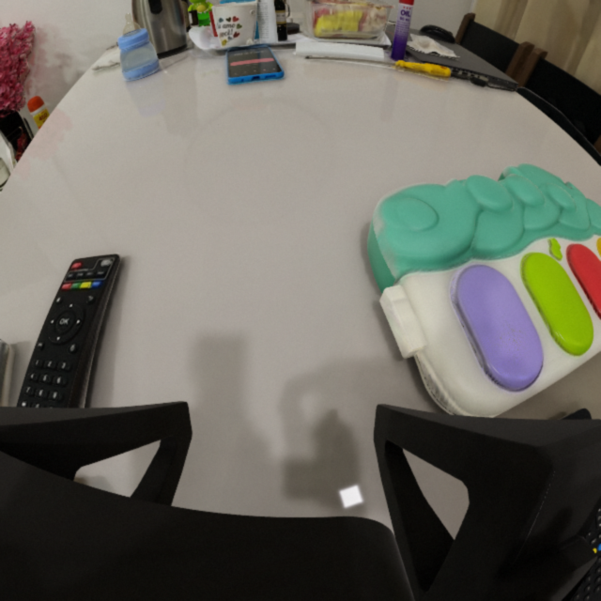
sideways and vertical correction to aim the gripper at the toy piano at (526,297)?
a. right 0.15 meters / up 0.04 meters b. left 0.15 meters / up 0.04 meters c. right 0.15 meters / down 0.04 meters d. left 0.15 meters / down 0.04 meters
Answer: a
In the photo, does the black remote at (50,359) appear to the left of the hand?
a. Yes b. No
Answer: a
How far forward of the tool tip is the black remote at (50,359), along the tool axis?
a. 0.17 meters b. 0.08 meters c. 0.04 meters
Answer: c
Is the gripper's aim off the spot at (358,268) by no more than 0.03 meters?
a. No b. Yes
Answer: a
Needed: the hand-frame displacement taking the fingertips to the spot at (323,286).
a. right 0.02 meters / down 0.04 meters / forward 0.10 meters b. right 0.02 meters / up 0.04 meters / forward 0.10 meters c. left 0.02 meters / down 0.04 meters / forward 0.10 meters d. left 0.02 meters / up 0.04 meters / forward 0.10 meters
Answer: b
